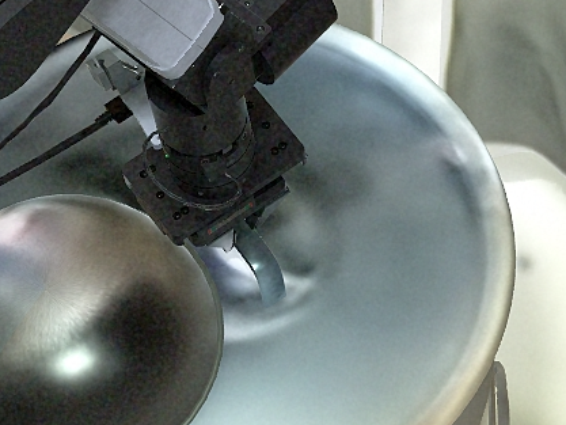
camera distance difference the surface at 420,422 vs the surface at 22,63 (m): 0.4
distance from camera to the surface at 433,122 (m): 2.4
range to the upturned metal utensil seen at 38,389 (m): 2.2
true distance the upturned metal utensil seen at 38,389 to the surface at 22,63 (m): 0.4
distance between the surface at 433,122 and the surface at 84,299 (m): 0.3
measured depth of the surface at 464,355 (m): 2.3
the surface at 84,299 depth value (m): 2.2
